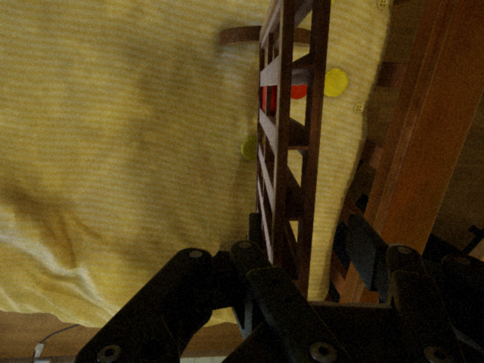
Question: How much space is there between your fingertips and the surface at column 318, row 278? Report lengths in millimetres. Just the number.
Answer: 354

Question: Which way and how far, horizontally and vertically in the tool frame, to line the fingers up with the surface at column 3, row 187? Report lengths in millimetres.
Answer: left by 315; down by 41

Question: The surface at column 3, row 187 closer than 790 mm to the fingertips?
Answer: Yes.

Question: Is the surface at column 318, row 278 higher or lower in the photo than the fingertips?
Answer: Lower.

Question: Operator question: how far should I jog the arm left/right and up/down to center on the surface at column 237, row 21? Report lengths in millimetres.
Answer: left by 44; up by 141

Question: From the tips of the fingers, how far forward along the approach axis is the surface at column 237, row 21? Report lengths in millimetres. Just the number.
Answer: 233

